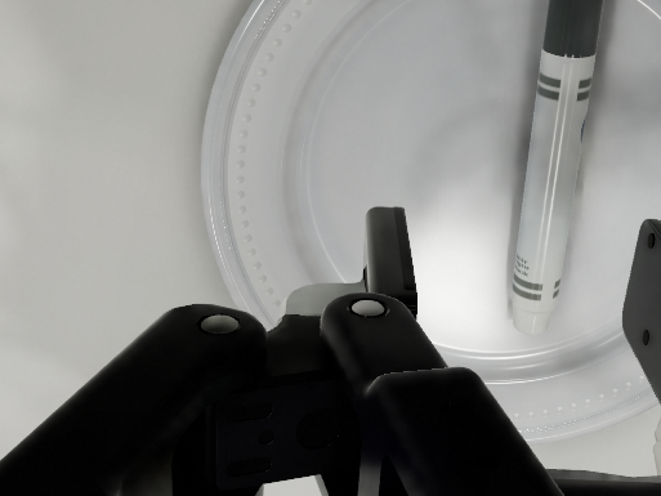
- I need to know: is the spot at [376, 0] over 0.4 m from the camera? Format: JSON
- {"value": false}
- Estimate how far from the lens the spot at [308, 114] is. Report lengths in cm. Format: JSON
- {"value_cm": 29.4}
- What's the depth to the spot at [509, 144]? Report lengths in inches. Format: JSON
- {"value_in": 11.7}
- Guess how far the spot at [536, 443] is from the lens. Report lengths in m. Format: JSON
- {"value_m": 0.330}
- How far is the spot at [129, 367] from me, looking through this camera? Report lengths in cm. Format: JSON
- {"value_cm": 10.9}
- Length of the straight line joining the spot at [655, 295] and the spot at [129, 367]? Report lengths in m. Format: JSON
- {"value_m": 0.090}
